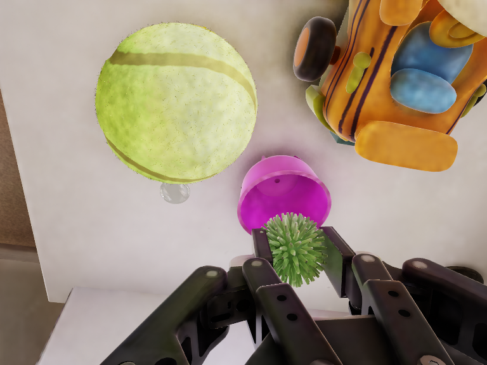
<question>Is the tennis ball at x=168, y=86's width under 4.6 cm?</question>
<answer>no</answer>
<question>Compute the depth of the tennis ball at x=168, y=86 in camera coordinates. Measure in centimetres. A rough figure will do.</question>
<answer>9 cm</answer>
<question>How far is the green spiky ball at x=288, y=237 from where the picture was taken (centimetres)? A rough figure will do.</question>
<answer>15 cm</answer>
